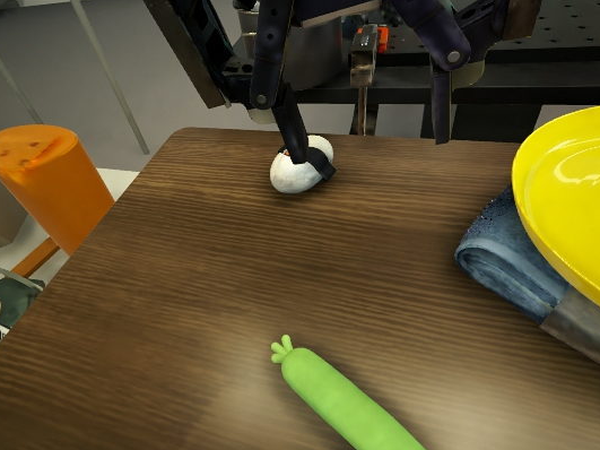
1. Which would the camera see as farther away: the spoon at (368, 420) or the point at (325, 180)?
That's the point at (325, 180).
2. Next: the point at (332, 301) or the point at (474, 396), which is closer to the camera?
It looks like the point at (474, 396) is nearer.
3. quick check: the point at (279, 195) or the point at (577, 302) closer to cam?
Going with the point at (577, 302).
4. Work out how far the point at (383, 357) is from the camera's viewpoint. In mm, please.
203 millimeters or so.
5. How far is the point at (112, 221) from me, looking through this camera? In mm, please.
Maybe 298 millimeters.
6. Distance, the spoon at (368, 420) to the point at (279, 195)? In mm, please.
roughly 177 millimeters
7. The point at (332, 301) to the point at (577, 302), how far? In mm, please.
Straight line: 121 millimeters.
